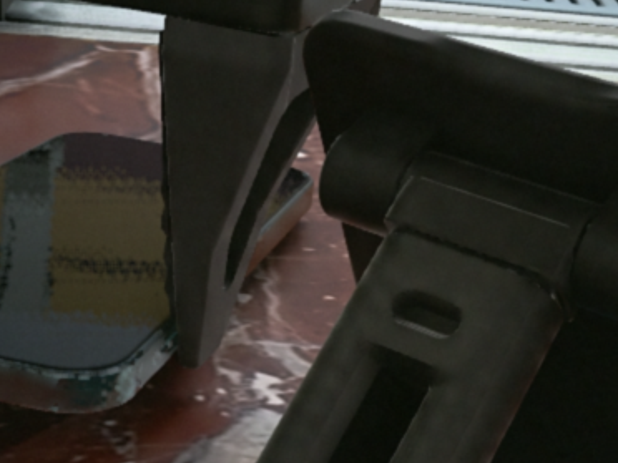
Q: Work out how far the black phone stand near <510, 228> is from the camera's viewpoint. [m]
A: 0.168 metres
Q: Can you see whether the surface at <534, 108> or the surface at <309, 301> is farther from the camera?
A: the surface at <309, 301>
Q: please estimate depth for the surface at <359, 121>
[m]
A: 0.186 metres
Q: So how far away from us is the surface at <411, 269> in this picture (m)?
A: 0.170 metres
Q: Estimate the distance between the camera and the surface at <549, 299>. [m]
A: 0.165 metres
Q: Report the depth value at the surface at <364, 110>. [m]
A: 0.190 metres
Q: How much distance separates the camera from the surface at <504, 116> (m)?
A: 0.174 metres
